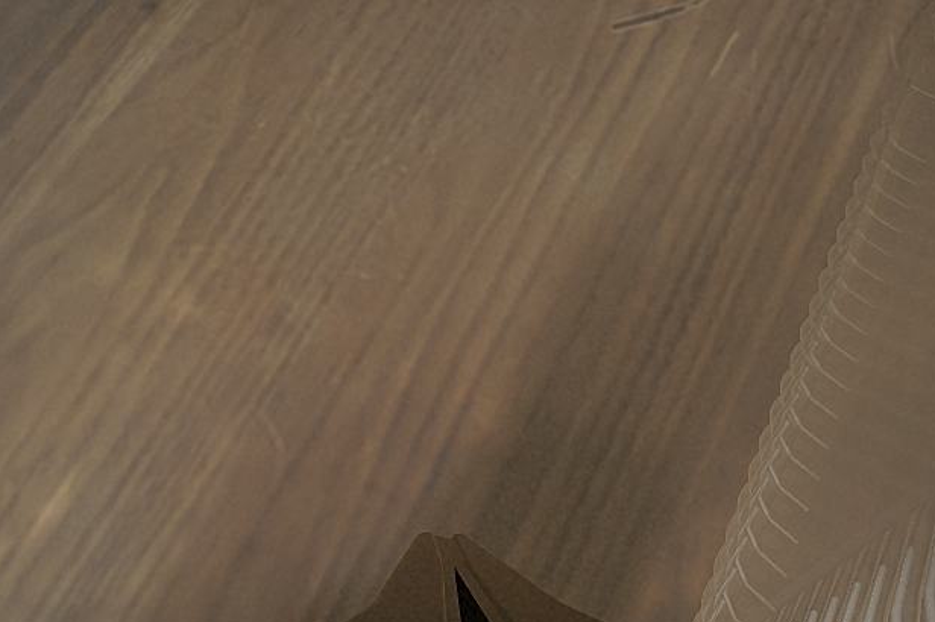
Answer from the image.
For the next grasp on point (46, 161), shift left or shift right?
=> left
Quick check: fingertips to point (46, 161), along the approach axis, how far (metres)?
=> 0.159
